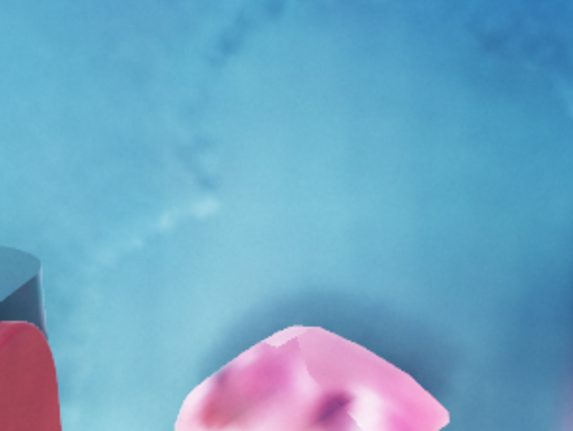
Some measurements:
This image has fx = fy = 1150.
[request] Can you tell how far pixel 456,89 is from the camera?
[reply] Estimated at 154 millimetres.
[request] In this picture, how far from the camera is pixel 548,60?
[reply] Its depth is about 152 millimetres.
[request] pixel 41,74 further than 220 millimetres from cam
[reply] no
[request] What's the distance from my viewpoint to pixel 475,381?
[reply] 162 millimetres, roughly.
